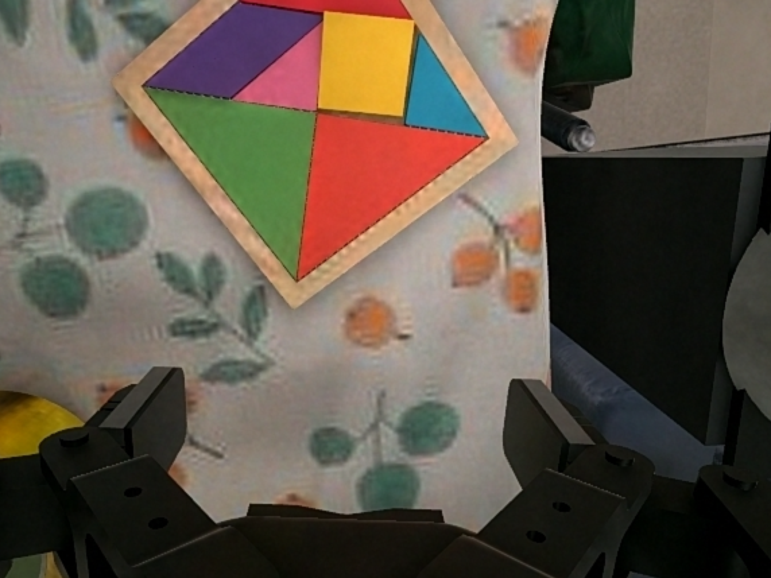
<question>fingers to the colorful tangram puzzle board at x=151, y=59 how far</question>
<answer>The straight-line distance between the gripper tips and the colorful tangram puzzle board at x=151, y=59 is 16.3 centimetres.</answer>
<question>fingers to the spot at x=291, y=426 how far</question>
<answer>The straight-line distance between the gripper tips and the spot at x=291, y=426 is 13.0 centimetres.</answer>
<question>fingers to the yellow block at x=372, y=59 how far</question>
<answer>The straight-line distance between the gripper tips and the yellow block at x=372, y=59 is 14.2 centimetres.</answer>
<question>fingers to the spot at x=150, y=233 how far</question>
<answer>The straight-line distance between the gripper tips and the spot at x=150, y=233 is 14.3 centimetres.</answer>
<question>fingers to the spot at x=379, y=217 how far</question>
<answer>The straight-line distance between the gripper tips and the spot at x=379, y=217 is 11.0 centimetres.</answer>
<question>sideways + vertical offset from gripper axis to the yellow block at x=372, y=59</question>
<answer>To center the yellow block at x=372, y=59 on the tool axis, the gripper moves 1.0 centimetres right and 9.9 centimetres up.</answer>
